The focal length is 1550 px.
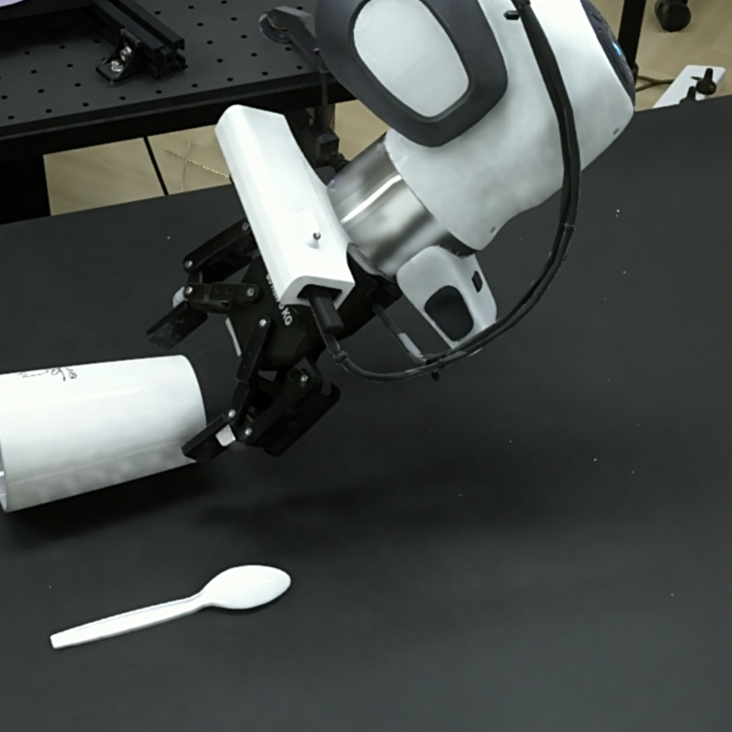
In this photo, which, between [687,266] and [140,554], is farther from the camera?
[687,266]

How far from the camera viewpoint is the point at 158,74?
4.124 feet

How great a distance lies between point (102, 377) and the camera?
95.0cm

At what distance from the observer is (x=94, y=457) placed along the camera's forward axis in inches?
36.85

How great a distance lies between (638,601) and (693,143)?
0.486m

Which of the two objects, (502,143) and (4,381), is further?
(4,381)

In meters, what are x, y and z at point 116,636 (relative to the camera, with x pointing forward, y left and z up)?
(0.902, 0.146, -0.158)

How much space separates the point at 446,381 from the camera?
106.8 centimetres

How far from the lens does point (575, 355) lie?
1.092 metres

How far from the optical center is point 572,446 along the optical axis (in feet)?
3.371

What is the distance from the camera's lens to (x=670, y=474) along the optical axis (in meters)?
1.013

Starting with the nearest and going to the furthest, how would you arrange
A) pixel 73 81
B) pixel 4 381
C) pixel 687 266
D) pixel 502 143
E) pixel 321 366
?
pixel 502 143 < pixel 4 381 < pixel 321 366 < pixel 687 266 < pixel 73 81

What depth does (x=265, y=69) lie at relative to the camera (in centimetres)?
128.2

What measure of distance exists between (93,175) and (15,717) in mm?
1695

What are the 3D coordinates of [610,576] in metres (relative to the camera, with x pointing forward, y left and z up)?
(0.949, -0.149, -0.128)

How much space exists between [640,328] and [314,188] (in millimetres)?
346

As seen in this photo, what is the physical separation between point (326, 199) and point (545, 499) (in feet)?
0.822
